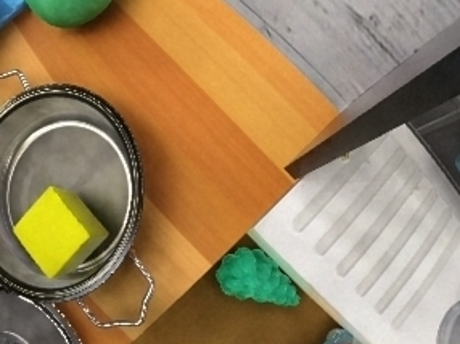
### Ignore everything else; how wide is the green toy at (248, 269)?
3.7 centimeters.

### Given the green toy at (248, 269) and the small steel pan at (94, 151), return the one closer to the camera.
The small steel pan.

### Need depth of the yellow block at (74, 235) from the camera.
11.1 centimeters.

